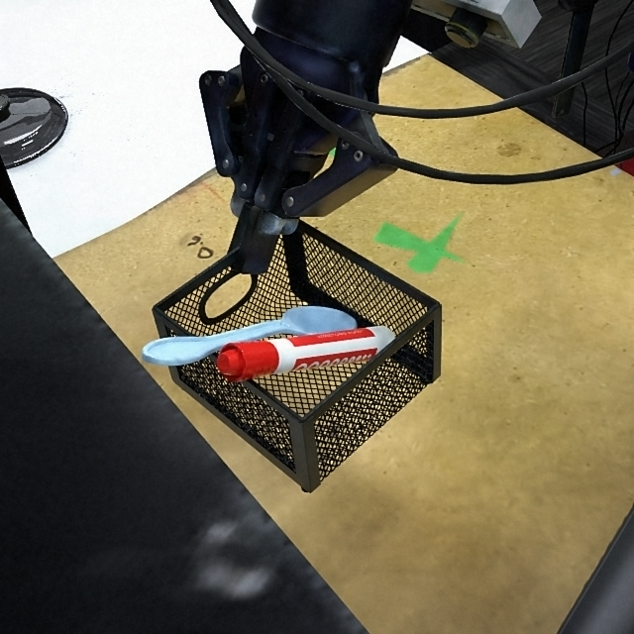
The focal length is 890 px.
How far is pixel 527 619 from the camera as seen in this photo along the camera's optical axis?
0.488 metres

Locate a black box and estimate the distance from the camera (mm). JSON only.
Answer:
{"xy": [294, 469], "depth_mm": 452}

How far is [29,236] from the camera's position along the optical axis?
295mm

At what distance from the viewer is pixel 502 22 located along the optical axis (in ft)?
1.513

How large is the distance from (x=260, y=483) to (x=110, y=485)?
33.9cm

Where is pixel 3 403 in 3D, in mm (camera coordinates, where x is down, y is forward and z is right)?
(24, 248, -87)

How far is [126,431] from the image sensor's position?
23.8 cm

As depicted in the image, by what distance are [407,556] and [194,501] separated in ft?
1.056

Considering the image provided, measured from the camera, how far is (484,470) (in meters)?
0.554

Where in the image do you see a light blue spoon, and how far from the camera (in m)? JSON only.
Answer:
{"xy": [306, 321], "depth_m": 0.500}

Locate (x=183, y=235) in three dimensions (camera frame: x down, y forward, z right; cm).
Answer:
(-6.6, 72.6, -10.8)

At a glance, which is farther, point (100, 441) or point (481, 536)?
point (481, 536)

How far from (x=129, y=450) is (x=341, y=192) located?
238 mm

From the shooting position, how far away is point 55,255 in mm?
720

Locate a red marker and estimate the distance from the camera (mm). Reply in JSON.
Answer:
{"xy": [368, 345], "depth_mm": 470}

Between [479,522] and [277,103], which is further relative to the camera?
[479,522]

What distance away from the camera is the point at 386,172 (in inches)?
17.30

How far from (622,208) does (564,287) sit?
0.338 ft

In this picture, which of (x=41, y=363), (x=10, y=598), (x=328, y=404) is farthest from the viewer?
(x=328, y=404)

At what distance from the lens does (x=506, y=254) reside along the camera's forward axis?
0.681 m
